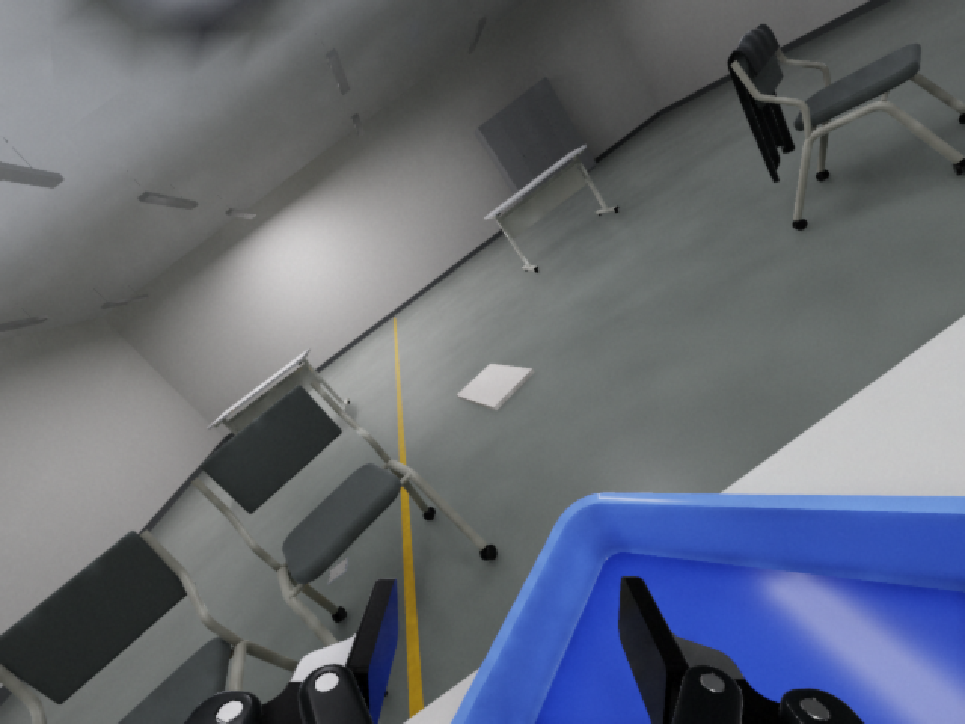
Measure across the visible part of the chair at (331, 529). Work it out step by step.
Physical size ≈ 59.5 cm
Edge pixels: (277, 574), (408, 466)
Apparent size = √((408 − 277)² + (574 − 466)²) = 170 px
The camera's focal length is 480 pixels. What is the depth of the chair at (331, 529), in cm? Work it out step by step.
Distance from the camera = focal length × physical size ÷ apparent size = 480 × 59.5 ÷ 170 = 168.0 cm
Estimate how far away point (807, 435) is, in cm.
39.1
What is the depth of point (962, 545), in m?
0.24
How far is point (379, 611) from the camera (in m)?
0.13
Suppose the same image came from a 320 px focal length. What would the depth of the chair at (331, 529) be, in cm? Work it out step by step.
Distance from the camera = focal length × physical size ÷ apparent size = 320 × 59.5 ÷ 170 = 112.0 cm
